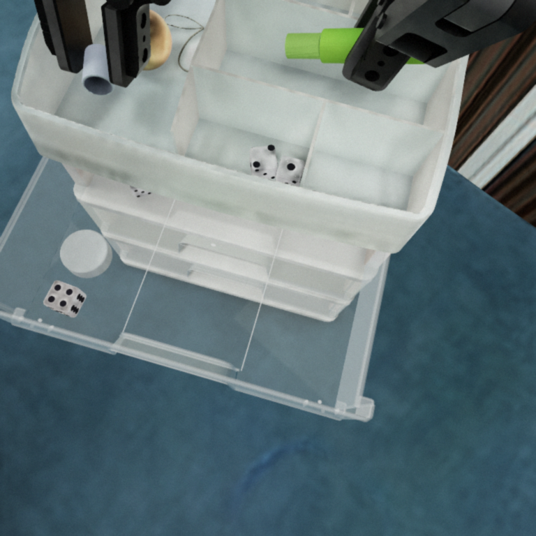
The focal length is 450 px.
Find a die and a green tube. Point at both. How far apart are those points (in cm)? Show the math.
Die: at (67, 303), depth ~ 25.8 cm
Green tube: at (334, 45), depth ~ 20.4 cm
Difference across the image ~ 18.9 cm
Depth difference = 25.8 - 20.4 = 5.4 cm
Straight-line distance = sqrt(difference across the image**2 + depth difference**2) = sqrt(18.9**2 + 5.4**2) = 19.7 cm
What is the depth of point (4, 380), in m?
0.38
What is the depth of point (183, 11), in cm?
28.0
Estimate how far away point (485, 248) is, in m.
0.45
